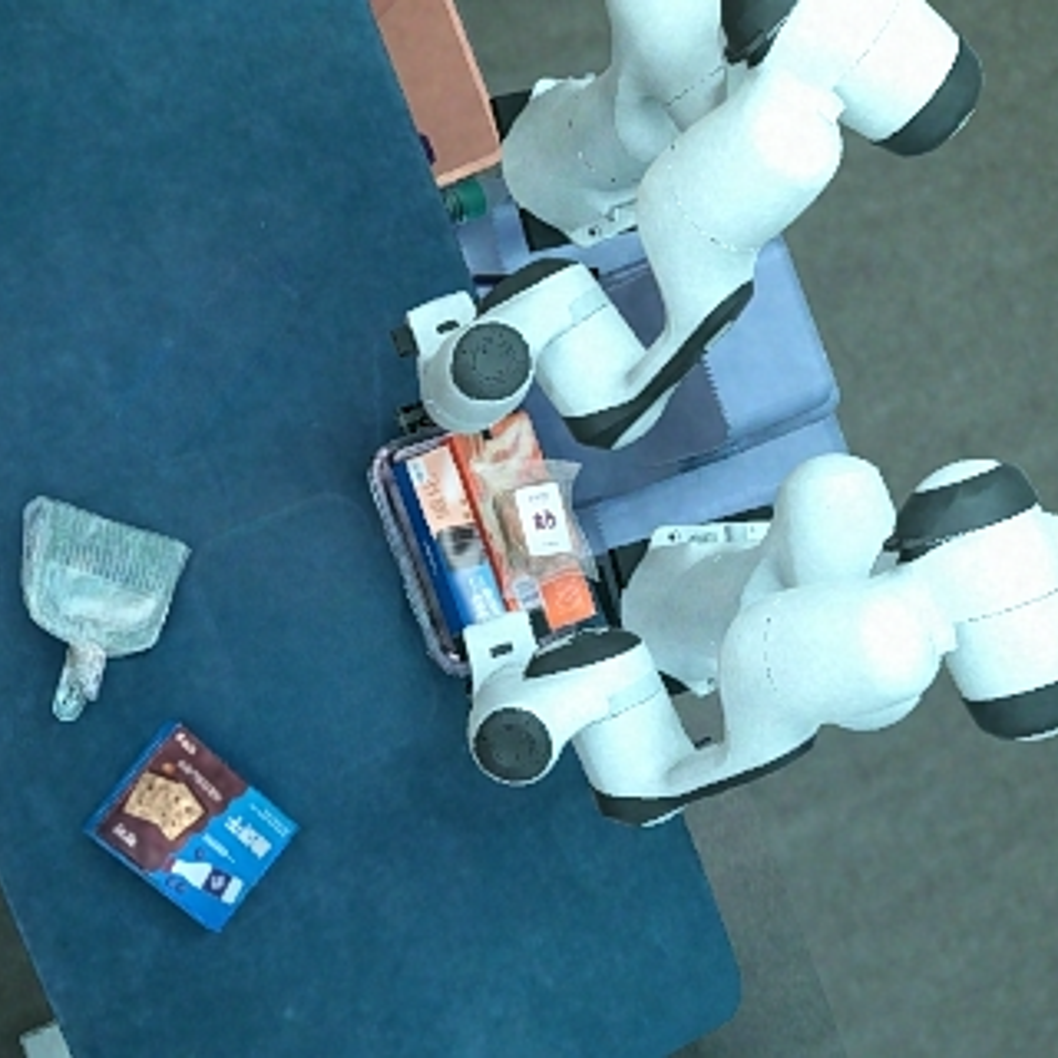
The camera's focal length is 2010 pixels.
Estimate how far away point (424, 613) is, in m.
2.049
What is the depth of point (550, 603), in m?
2.058
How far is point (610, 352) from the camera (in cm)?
178.1
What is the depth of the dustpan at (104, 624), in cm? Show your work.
Actual size ≈ 13.3 cm
Edges: (23, 598), (155, 641)
Size in the image = √((155 - 23)² + (641 - 598)²) = 139 px
Depth = focal length × actual size / size in the image = 2010 × 13.3 / 139 = 192.3 cm
